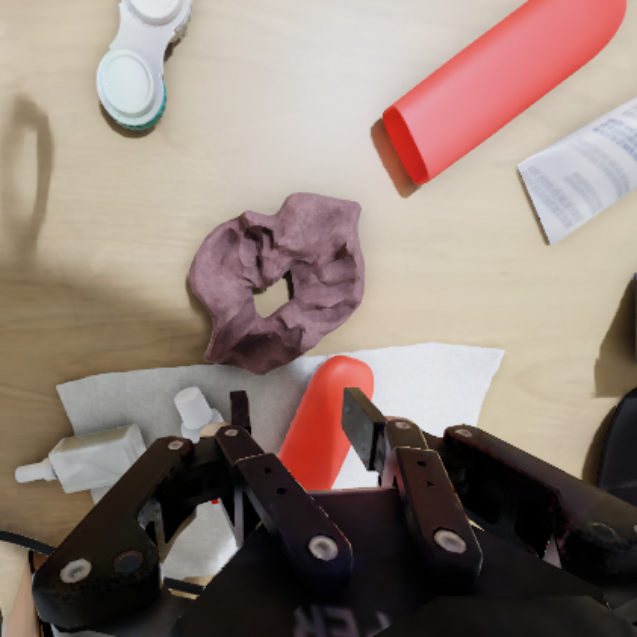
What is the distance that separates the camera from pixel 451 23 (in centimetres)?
21.4

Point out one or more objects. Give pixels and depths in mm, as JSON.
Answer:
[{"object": "red case", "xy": [543, 37], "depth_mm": 205}, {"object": "purple scrunchie", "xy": [271, 244], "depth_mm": 186}]

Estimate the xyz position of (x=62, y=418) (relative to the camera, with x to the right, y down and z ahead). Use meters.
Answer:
(-0.168, 0.067, 0.193)

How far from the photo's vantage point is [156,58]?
0.171 metres

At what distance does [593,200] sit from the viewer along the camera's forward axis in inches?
9.53

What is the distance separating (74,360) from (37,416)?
0.048 meters

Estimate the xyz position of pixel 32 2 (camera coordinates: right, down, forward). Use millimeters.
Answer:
(-134, -140, 162)

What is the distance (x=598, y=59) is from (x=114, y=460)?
1.120 feet

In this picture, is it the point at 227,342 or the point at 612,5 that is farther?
the point at 612,5

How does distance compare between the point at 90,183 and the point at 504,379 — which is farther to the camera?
the point at 504,379

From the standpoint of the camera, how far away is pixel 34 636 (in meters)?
0.159

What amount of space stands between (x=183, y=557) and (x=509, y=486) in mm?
240

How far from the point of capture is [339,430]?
0.715 ft

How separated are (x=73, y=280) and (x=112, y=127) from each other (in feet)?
0.268

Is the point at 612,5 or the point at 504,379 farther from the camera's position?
the point at 504,379

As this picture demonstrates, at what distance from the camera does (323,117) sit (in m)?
0.205

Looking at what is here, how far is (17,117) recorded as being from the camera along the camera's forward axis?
0.166 m

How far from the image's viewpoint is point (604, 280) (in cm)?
26.7
